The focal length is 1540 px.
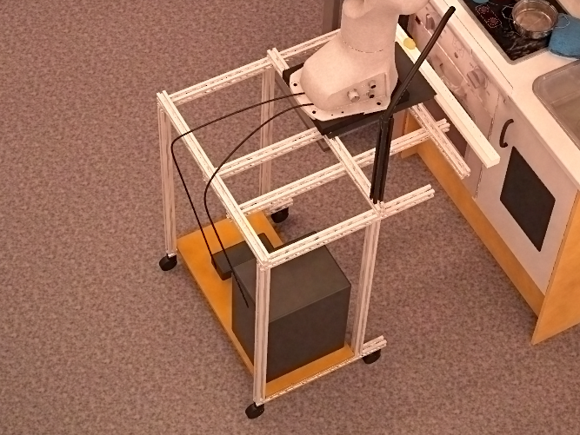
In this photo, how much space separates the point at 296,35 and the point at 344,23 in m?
1.120

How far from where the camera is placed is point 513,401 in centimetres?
350.0

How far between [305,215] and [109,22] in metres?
0.808

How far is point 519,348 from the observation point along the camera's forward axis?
3579 mm

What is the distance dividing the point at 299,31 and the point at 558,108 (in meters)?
1.054

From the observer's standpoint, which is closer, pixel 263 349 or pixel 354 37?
pixel 354 37

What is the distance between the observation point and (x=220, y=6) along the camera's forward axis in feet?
13.633

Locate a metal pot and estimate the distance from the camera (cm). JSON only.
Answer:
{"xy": [531, 22], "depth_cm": 329.4}

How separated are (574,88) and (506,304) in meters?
0.621

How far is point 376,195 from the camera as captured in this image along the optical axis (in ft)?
9.802

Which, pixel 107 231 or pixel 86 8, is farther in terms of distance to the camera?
pixel 86 8

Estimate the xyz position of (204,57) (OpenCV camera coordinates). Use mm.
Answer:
(-224, -420, 4050)

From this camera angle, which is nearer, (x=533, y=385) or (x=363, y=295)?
(x=363, y=295)

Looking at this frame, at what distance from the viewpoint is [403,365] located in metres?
3.543

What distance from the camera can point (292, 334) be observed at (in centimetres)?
328.5

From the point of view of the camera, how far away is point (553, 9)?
3278 millimetres

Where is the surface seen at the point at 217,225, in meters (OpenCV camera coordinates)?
(-0.170, 0.018, 3.642)

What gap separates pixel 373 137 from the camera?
154.22 inches
